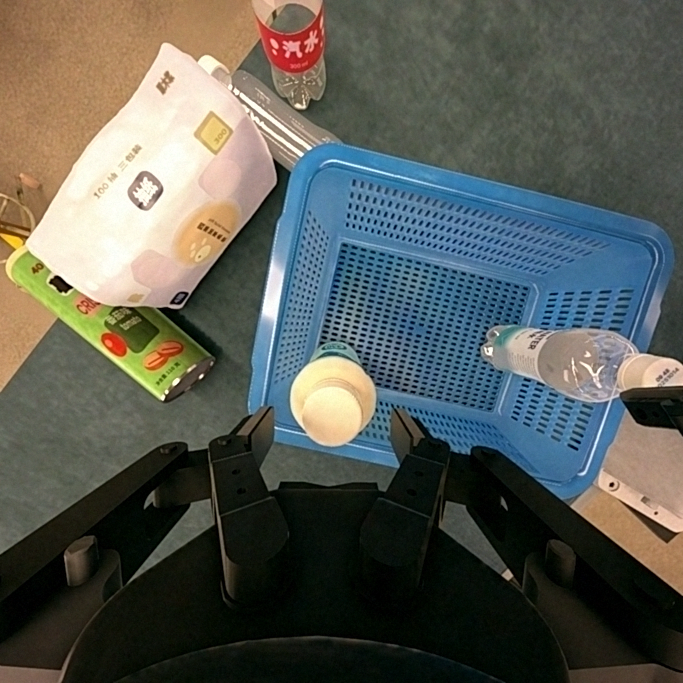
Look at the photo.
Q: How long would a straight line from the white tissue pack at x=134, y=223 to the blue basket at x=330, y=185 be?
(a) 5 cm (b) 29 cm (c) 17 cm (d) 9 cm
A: c
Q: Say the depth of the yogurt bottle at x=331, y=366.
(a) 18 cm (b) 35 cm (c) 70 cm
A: a
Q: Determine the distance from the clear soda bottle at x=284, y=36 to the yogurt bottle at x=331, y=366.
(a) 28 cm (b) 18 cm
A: a
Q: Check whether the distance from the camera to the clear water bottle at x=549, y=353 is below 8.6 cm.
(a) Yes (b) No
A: b
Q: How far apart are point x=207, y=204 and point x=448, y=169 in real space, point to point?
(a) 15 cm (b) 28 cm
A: b
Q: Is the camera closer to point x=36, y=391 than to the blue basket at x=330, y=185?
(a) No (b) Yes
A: a
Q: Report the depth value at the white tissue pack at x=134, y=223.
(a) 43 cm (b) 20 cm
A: b
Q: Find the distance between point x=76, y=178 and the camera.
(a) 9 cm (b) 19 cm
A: b
